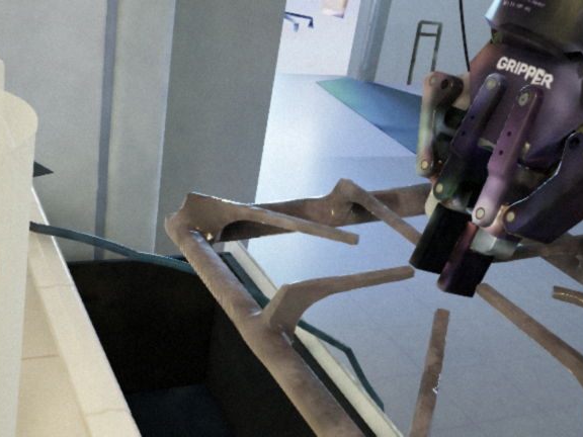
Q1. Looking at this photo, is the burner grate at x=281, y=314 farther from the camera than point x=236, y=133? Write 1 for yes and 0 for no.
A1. 0

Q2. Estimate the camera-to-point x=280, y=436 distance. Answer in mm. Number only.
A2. 1094

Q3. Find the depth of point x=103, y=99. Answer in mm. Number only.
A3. 1103

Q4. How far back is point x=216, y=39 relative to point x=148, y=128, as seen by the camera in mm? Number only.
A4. 958

